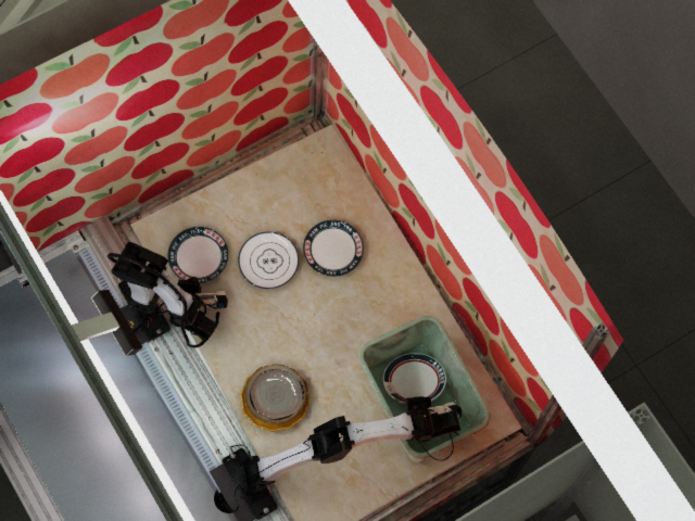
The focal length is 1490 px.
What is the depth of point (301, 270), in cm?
441.2
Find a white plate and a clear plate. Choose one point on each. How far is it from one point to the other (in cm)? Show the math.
White plate: pixel (414, 375), depth ≈ 427.0 cm
Clear plate: pixel (270, 392), depth ≈ 424.4 cm
Gap across the image ≈ 41.1 cm
Depth gap = 427.0 - 424.4 = 2.6 cm
Distance = √(gap across the image² + depth gap²) = √(41.1² + 2.6²) = 41.2 cm
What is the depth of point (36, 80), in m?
3.560
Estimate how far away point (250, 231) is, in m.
4.450
